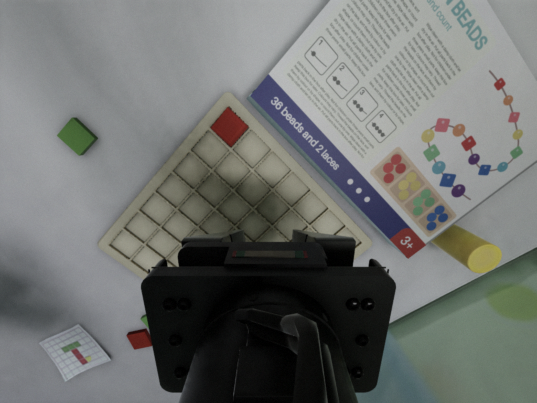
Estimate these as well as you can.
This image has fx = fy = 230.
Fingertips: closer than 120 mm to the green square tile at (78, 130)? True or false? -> False.
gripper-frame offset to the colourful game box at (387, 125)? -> That's 98 mm right, 90 mm up and 23 mm forward.
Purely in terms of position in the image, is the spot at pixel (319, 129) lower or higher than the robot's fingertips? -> The spot at pixel (319, 129) is higher in the image.
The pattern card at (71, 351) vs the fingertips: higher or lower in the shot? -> In the shot, the pattern card at (71, 351) appears lower than the fingertips.
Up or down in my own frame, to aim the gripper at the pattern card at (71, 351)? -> To aim directly at the pattern card at (71, 351), the end effector must shift, in its own frame, down.
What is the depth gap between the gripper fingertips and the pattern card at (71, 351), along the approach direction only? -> Roughly 54 mm.
